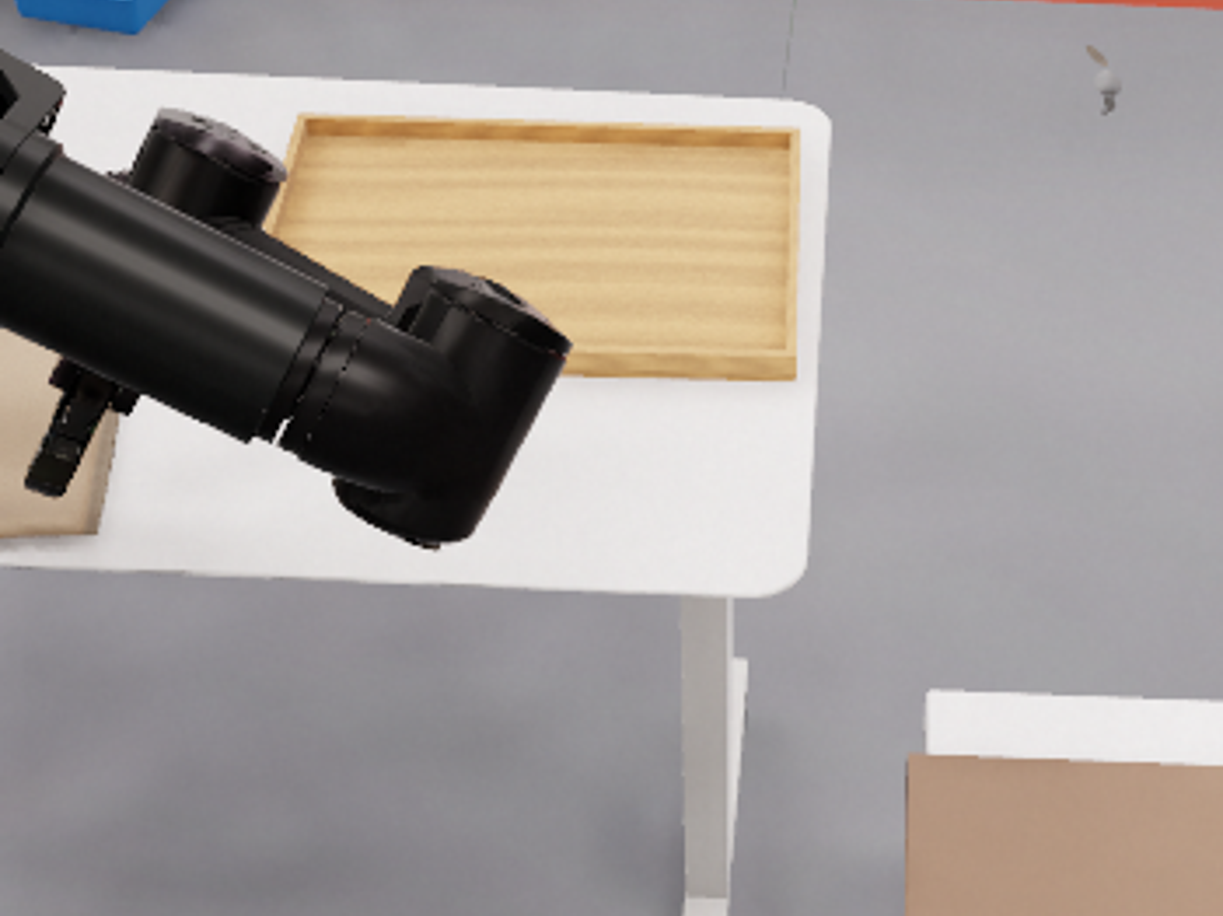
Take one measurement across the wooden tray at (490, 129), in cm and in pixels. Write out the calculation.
Physical span ≈ 40.1 cm
Opposite edges: (308, 124), (789, 138)
Apparent span = √((789 − 308)² + (138 − 124)²) = 481 px
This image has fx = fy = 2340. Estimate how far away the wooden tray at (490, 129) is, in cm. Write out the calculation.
Depth = focal length × physical span ÷ apparent span = 2340 × 40.1 ÷ 481 = 195.1 cm
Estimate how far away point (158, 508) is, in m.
1.63
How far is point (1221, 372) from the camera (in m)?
3.03
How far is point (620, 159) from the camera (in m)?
1.95
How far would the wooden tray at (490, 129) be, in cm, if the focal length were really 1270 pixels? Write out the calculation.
Depth = focal length × physical span ÷ apparent span = 1270 × 40.1 ÷ 481 = 105.9 cm
